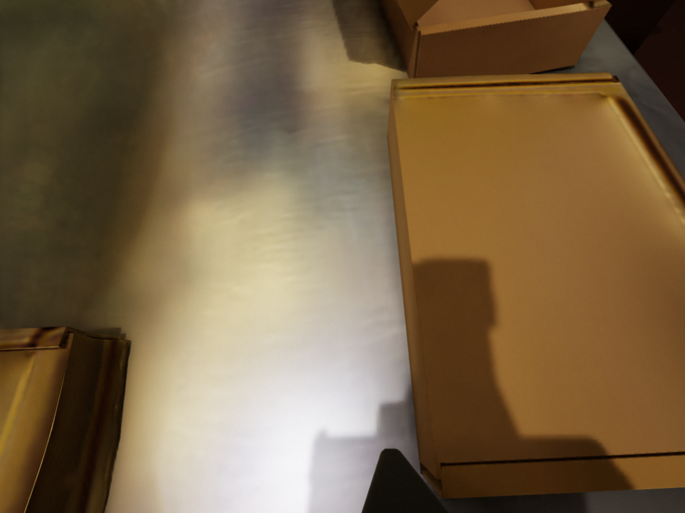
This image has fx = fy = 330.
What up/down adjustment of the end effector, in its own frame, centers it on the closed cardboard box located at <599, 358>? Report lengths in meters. up: 0.017 meters
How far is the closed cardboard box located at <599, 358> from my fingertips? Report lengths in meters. 0.081 meters
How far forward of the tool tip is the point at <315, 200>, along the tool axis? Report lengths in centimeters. 11.5 centimeters
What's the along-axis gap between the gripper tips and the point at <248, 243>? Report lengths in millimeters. 100 millimeters
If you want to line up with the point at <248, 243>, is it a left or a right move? left
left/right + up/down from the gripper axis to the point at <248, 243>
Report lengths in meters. left: 0.071 meters, up: 0.050 meters
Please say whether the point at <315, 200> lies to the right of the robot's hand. no
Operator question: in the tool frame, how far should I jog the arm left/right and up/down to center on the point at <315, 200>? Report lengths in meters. left: 0.035 meters, up: 0.074 meters
